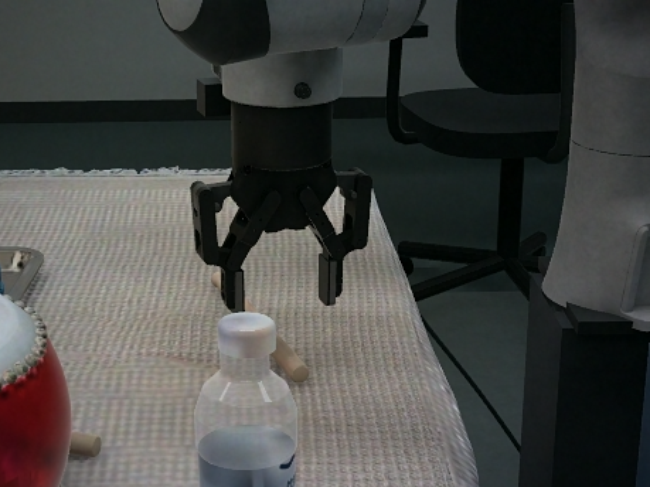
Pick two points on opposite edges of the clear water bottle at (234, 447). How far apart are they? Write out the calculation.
True size ≈ 5.3 cm
Opposite edges: (196, 447), (295, 447)
Apparent size = 295 − 196 = 99 px
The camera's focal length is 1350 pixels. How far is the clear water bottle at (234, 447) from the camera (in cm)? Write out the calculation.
Distance = focal length × true size / apparent size = 1350 × 5.3 / 99 = 72.3 cm
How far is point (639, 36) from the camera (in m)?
1.104
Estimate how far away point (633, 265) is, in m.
1.125
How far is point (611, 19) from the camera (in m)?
1.126
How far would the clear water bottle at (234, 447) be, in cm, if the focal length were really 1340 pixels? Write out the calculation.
Distance = focal length × true size / apparent size = 1340 × 5.3 / 99 = 71.7 cm
